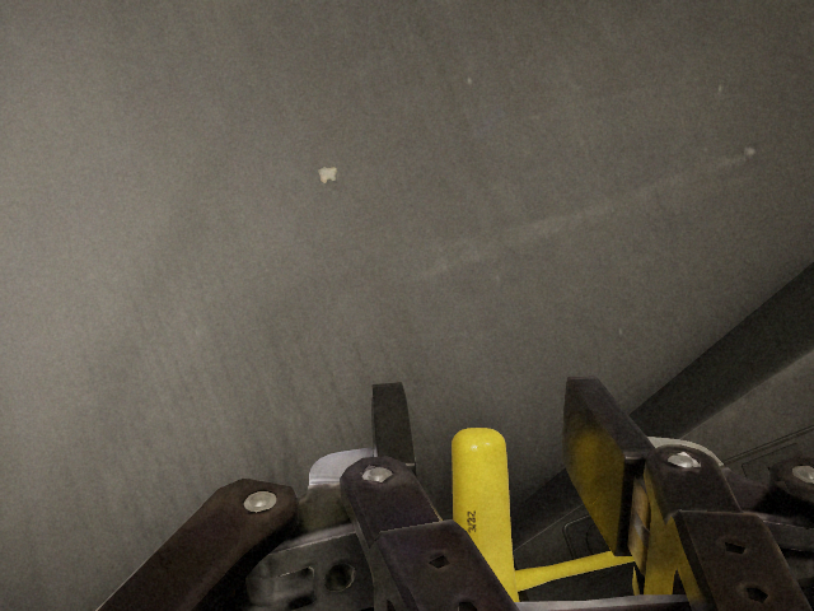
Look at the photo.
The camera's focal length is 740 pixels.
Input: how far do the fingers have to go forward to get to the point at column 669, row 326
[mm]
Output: 58
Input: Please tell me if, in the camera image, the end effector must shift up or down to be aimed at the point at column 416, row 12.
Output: up
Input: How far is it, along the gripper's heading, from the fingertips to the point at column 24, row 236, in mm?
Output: 36
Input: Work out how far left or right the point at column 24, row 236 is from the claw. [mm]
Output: left by 109
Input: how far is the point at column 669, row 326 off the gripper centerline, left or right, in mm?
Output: right by 69
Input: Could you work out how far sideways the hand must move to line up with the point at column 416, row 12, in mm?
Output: left by 7
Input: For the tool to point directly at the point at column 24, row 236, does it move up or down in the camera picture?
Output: up
